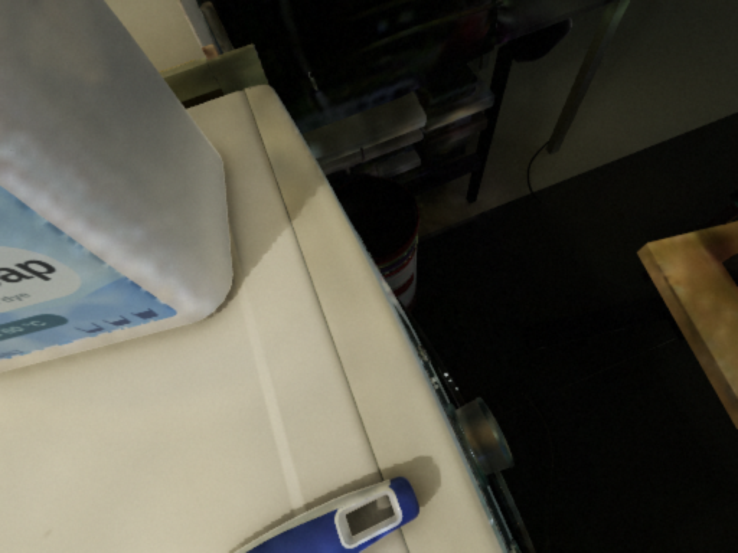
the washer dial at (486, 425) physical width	24 millimeters
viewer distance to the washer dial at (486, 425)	263 millimeters
